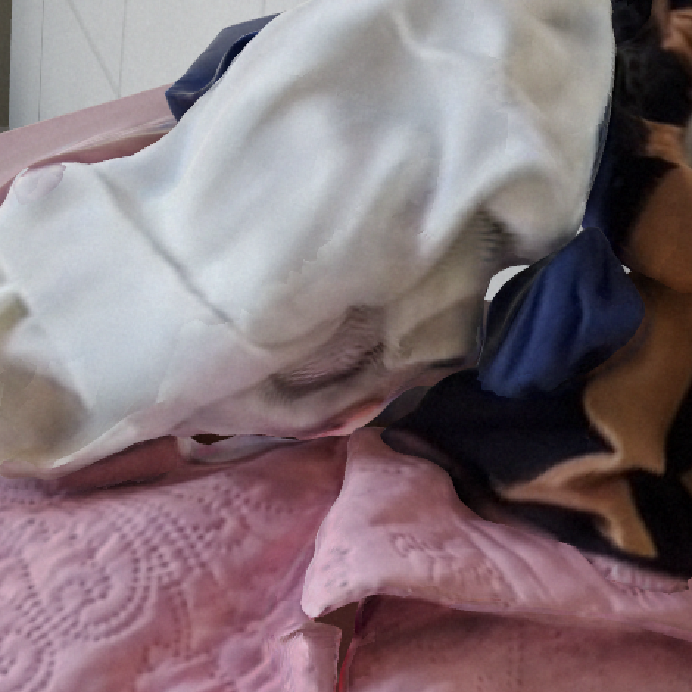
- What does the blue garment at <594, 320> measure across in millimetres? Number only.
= 48
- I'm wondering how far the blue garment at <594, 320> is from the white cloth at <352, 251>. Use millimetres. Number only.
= 68
